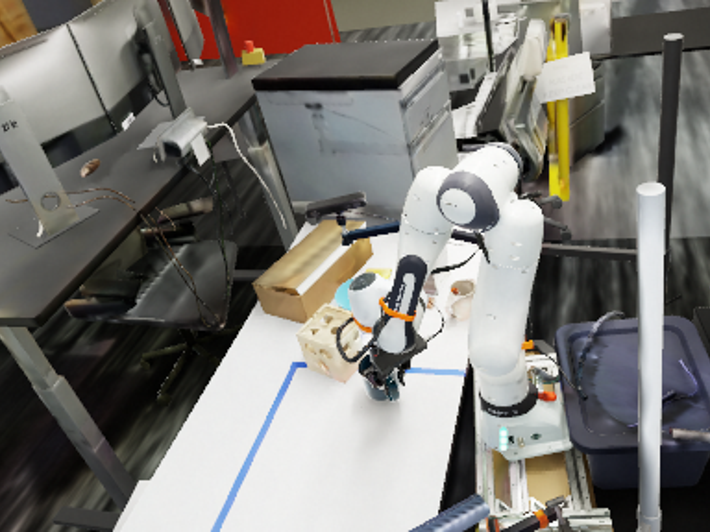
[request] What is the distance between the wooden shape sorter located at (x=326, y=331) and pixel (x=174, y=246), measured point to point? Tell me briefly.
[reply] About 1.56 m, straight-line.
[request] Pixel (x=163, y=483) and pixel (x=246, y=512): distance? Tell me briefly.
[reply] The distance is about 0.27 m.
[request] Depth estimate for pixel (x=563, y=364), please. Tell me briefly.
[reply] Approximately 1.44 m.
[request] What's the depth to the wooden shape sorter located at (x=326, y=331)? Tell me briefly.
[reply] 1.80 m from the camera.
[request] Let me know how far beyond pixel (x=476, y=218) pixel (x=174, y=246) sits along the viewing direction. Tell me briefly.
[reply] I'd say 2.00 m.
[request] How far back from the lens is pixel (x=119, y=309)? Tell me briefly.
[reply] Estimated at 2.61 m.
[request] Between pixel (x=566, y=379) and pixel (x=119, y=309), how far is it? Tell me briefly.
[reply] 1.86 m
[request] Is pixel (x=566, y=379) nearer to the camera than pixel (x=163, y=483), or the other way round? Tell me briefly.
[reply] Should be pixel (x=566, y=379).
